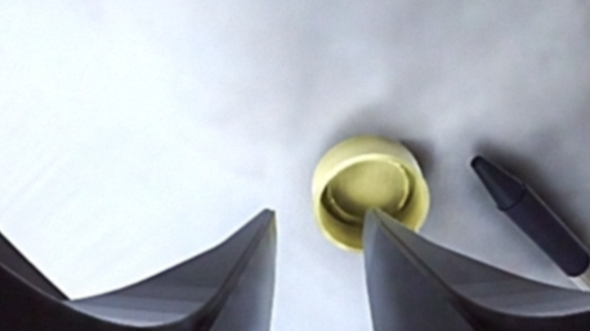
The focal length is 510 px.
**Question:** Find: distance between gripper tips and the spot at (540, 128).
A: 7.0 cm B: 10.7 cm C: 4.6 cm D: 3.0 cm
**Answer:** A

